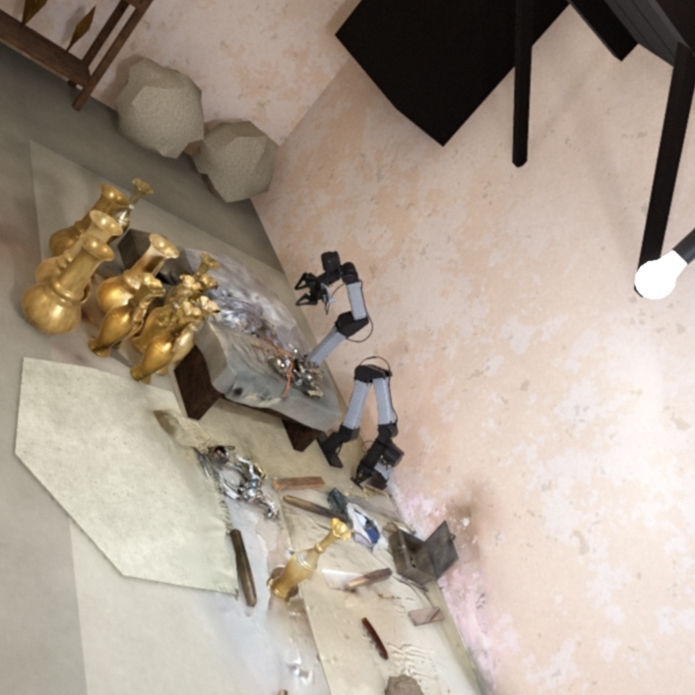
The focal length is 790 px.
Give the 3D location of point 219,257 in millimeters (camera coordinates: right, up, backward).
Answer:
(-604, 423, -3732)

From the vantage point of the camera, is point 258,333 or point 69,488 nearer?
point 69,488

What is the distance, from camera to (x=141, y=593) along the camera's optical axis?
2002mm

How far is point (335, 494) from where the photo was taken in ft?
9.739

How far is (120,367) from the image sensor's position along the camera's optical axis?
2.669 metres

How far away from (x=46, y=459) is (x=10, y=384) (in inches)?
10.93

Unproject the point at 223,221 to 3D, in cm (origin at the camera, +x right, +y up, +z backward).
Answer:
(-68.1, 69.7, -437.7)

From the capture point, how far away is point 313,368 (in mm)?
3013

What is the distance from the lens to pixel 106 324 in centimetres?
257.7

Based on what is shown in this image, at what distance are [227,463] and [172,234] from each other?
1489 millimetres

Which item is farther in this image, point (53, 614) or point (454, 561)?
point (454, 561)

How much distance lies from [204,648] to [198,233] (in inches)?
95.35

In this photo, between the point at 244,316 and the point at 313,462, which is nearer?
the point at 313,462

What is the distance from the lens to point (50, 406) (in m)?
2.275

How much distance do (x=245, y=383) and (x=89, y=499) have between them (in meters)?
0.732

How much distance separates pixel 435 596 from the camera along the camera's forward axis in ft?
9.681

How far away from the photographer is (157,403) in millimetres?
2651

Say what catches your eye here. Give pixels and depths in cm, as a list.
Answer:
- fringed mat (165, 505): 229.8 cm
- bench (201, 392): 270.4 cm
- open box (426, 556): 303.1 cm
